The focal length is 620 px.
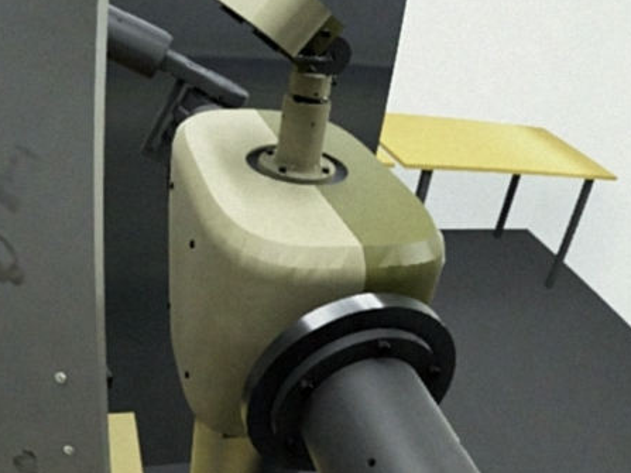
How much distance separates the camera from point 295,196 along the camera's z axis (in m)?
0.485

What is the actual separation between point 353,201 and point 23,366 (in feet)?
1.020

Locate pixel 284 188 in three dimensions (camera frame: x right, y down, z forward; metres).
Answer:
(-0.025, -0.038, 0.496)

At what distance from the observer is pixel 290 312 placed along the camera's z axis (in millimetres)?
425

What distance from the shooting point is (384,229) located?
0.461 meters

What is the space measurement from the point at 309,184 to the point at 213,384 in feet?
0.611

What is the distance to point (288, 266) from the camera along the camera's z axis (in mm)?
412

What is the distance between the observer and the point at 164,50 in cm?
81.7

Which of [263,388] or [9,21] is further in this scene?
[263,388]

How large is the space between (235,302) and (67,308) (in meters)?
0.132

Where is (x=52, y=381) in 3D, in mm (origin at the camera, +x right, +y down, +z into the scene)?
(-221, 122, 482)

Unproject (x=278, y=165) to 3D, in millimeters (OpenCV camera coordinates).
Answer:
(-31, -61, 531)

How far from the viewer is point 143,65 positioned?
820mm

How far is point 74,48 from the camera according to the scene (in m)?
0.348

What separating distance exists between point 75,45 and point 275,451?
0.317m

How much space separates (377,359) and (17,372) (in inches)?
12.15

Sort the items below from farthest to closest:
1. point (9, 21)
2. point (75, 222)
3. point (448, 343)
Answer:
point (448, 343) > point (75, 222) > point (9, 21)

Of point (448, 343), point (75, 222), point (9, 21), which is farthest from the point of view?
point (448, 343)

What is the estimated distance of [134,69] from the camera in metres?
0.829

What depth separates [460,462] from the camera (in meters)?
0.345

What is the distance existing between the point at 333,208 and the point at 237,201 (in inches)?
2.90

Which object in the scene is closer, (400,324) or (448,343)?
(400,324)

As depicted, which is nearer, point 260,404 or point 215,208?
point 260,404
